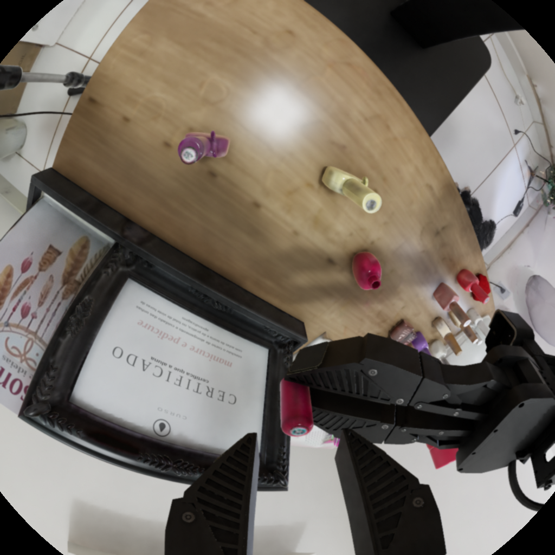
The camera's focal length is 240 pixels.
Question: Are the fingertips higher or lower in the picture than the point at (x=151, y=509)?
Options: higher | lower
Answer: higher

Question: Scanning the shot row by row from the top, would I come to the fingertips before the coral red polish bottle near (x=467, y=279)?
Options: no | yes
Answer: no

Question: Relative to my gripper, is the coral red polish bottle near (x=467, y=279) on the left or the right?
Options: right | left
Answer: right

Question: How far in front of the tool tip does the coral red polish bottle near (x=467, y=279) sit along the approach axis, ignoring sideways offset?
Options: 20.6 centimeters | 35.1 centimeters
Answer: 20.6 centimeters

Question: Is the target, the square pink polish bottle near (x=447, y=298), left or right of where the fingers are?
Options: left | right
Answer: right

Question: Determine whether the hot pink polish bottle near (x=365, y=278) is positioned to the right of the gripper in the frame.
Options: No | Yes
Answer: Yes

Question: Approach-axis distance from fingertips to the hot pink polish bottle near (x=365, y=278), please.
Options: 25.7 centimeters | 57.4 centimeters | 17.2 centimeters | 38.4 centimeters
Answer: 17.2 centimeters

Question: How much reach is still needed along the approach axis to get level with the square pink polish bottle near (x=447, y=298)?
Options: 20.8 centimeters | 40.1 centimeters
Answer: 20.8 centimeters

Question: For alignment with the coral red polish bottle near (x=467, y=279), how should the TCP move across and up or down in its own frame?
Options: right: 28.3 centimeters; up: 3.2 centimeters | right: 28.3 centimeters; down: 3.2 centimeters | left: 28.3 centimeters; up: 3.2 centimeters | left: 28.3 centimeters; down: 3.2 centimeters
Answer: right: 28.3 centimeters; up: 3.2 centimeters

